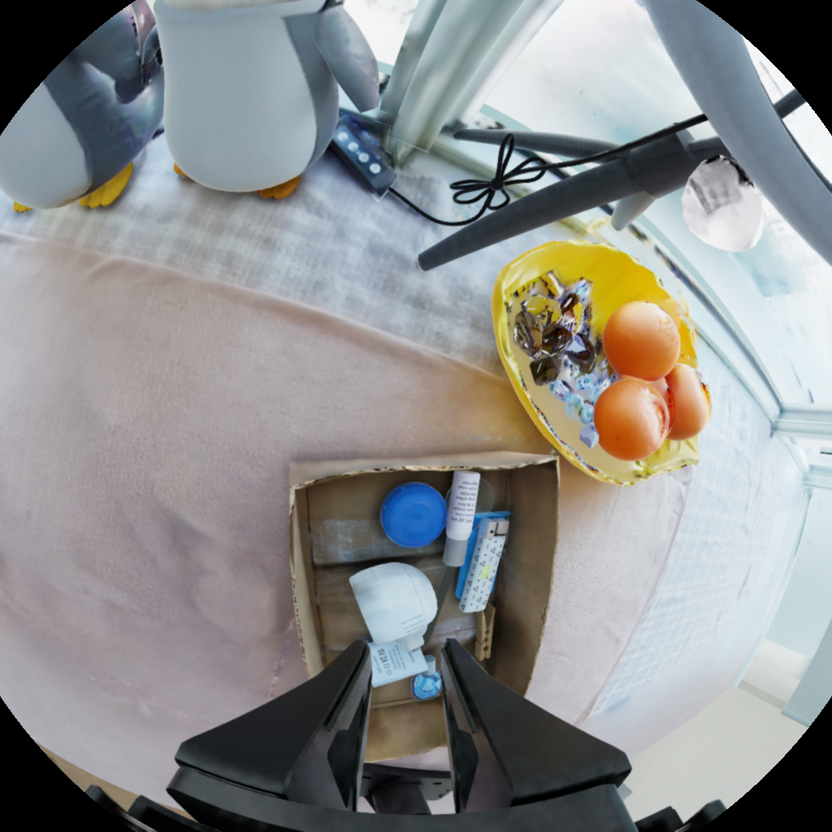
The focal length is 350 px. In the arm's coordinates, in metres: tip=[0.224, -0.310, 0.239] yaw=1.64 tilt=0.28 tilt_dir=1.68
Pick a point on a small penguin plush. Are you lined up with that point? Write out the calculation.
Small penguin plush: pixel (230, 110)
Going straight down, the gripper lands at: (355, 522)
Offset right in the picture ≈ -0.091 m
Offset up in the picture ≈ 0.256 m
Picture right, in the arm's axes = (cos(yaw), sin(yaw)) = (cos(1.64), sin(1.64)) = (-0.069, 0.998)
Picture up, in the arm's axes = (-sin(yaw), cos(yaw)) = (-0.998, -0.069)
Move = offset right × picture right + offset up × picture up = -0.091 × (-0.069, 0.998) + 0.256 × (-0.998, -0.069) = (-0.249, -0.108) m
New position = tip + move = (0.224, -0.310) + (-0.249, -0.108) = (-0.025, -0.418) m
Length of the move = √((-0.249)² + (-0.108)²) = 0.271 m
Lined up (within 0.02 m)? 0.271 ≥ 0.02, so no
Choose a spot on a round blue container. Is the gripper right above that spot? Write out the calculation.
Round blue container: pixel (426, 510)
Going straight down, the gripper lands at: (355, 522)
Offset right in the picture ≈ 0.049 m
Offset up in the picture ≈ 0.011 m
Picture right, in the arm's axes = (cos(yaw), sin(yaw)) = (cos(1.64), sin(1.64)) = (-0.069, 0.998)
Picture up, in the arm's axes = (-sin(yaw), cos(yaw)) = (-0.998, -0.069)
Move = offset right × picture right + offset up × picture up = 0.049 × (-0.069, 0.998) + 0.011 × (-0.998, -0.069) = (-0.014, 0.048) m
New position = tip + move = (0.224, -0.310) + (-0.014, 0.048) = (0.210, -0.262) m
Length of the move = √((-0.014)² + 0.048²) = 0.050 m
Lined up (within 0.02 m)? 0.050 ≥ 0.02, so no
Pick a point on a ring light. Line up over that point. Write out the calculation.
Ring light: pixel (722, 219)
Going straight down, the gripper lands at: (355, 522)
Offset right in the picture ≈ 0.146 m
Offset up in the picture ≈ 0.179 m
Picture right, in the arm's axes = (cos(yaw), sin(yaw)) = (cos(1.64), sin(1.64)) = (-0.069, 0.998)
Picture up, in the arm's axes = (-sin(yaw), cos(yaw)) = (-0.998, -0.069)
Move = offset right × picture right + offset up × picture up = 0.146 × (-0.069, 0.998) + 0.179 × (-0.998, -0.069) = (-0.189, 0.133) m
New position = tip + move = (0.224, -0.310) + (-0.189, 0.133) = (0.035, -0.177) m
Length of the move = √((-0.189)² + 0.133²) = 0.231 m
Already lined up (within 0.02 m)? 0.231 ≥ 0.02, so no
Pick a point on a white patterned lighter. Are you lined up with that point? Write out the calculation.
White patterned lighter: pixel (482, 585)
Going straight down, the gripper lands at: (355, 522)
Offset right in the picture ≈ 0.095 m
Offset up in the picture ≈ -0.058 m
Picture right, in the arm's axes = (cos(yaw), sin(yaw)) = (cos(1.64), sin(1.64)) = (-0.069, 0.998)
Picture up, in the arm's axes = (-sin(yaw), cos(yaw)) = (-0.998, -0.069)
Move = offset right × picture right + offset up × picture up = 0.095 × (-0.069, 0.998) + (-0.058) × (-0.998, -0.069) = (0.051, 0.099) m
New position = tip + move = (0.224, -0.310) + (0.051, 0.099) = (0.275, -0.211) m
Length of the move = √(0.051² + 0.099²) = 0.111 m
Lined up (within 0.02 m)? 0.111 ≥ 0.02, so no
